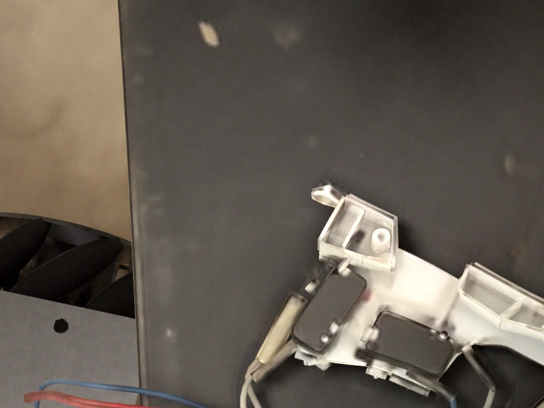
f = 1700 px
Now determine: pixel (336, 299) or pixel (14, 156), which is farther from the camera? -> pixel (14, 156)
Now determine: pixel (321, 383) or pixel (60, 296), which is farther from the camera? -> pixel (60, 296)
Now determine: pixel (94, 396) or pixel (539, 391), which is farther from the camera? -> pixel (94, 396)
Tell me the distance from the camera to the door switch assembly near (415, 329). -> 578 mm
